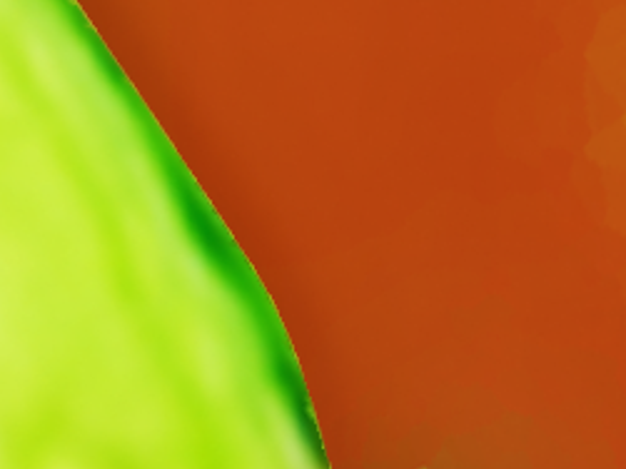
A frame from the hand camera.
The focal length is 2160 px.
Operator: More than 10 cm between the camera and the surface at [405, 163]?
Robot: yep
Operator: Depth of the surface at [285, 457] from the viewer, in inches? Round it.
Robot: roughly 7 in
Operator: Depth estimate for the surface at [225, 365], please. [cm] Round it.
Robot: roughly 18 cm
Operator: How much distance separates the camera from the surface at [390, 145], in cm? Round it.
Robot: roughly 21 cm
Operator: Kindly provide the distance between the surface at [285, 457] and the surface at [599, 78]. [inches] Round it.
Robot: roughly 2 in
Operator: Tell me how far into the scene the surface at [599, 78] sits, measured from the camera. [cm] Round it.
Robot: roughly 20 cm
